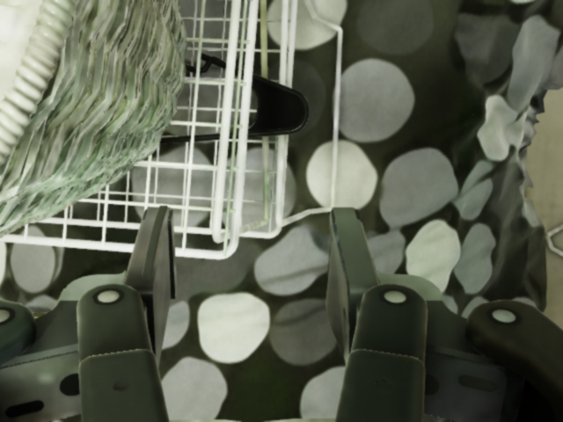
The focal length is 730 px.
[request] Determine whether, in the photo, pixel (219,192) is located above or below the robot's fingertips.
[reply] above
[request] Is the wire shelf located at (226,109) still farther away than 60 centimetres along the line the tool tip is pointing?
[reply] nope
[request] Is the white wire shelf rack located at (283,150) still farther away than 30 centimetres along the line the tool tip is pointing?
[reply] yep
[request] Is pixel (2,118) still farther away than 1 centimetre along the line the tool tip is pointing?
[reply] yep
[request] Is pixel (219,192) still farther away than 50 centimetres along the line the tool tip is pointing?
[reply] nope
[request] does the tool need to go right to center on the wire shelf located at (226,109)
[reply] nope
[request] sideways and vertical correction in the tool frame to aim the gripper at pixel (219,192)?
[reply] left 1.9 centimetres, then down 10.5 centimetres
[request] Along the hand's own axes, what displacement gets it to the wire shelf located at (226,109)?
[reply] left 1.5 centimetres, then down 5.9 centimetres, then forward 26.7 centimetres
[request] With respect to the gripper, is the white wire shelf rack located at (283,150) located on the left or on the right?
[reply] right
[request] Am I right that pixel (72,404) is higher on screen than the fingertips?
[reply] nope
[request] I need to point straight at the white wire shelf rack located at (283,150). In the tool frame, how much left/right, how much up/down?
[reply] right 2.9 centimetres, then down 15.0 centimetres
